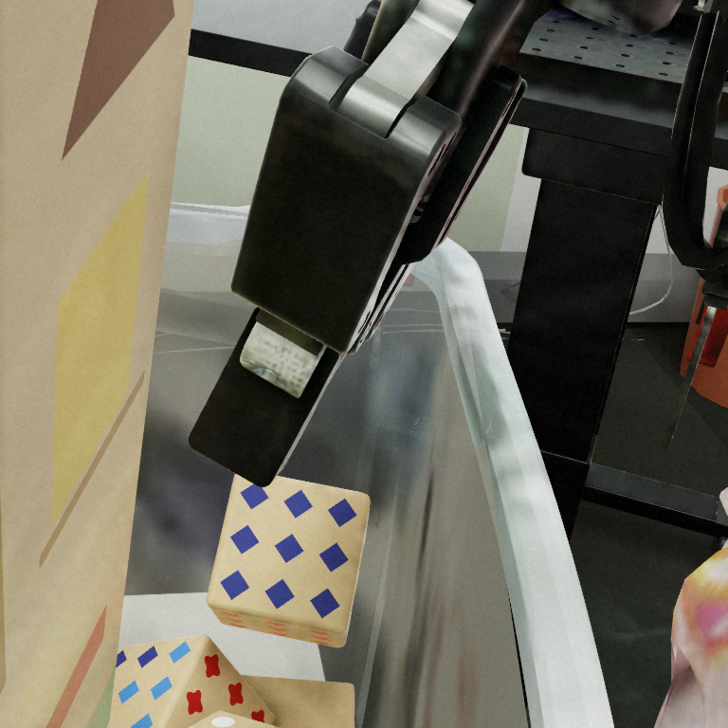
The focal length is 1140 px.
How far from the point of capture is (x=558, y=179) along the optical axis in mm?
730

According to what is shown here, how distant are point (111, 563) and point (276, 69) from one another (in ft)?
1.555

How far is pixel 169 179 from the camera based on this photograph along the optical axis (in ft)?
0.643

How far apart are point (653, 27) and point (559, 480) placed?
0.643 m

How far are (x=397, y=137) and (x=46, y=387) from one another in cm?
6.8

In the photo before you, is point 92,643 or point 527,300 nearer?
point 92,643

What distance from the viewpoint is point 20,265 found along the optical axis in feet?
0.452

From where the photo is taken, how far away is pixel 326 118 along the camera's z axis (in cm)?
18.5

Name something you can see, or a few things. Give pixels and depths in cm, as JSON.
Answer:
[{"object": "wooden puzzle cube", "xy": [317, 544], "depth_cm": 44.0}]

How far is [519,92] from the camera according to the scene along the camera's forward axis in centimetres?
24.8

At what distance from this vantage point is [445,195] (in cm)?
23.1

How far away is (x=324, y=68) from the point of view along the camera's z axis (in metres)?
0.187

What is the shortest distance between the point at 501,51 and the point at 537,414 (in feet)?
2.058

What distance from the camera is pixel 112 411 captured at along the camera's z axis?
213 mm

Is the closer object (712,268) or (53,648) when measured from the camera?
(53,648)

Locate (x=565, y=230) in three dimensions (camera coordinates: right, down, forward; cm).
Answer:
(13.4, -8.9, 75.7)

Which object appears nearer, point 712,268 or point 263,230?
point 263,230

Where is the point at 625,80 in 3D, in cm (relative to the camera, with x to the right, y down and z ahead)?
(15.3, -16.6, 66.6)
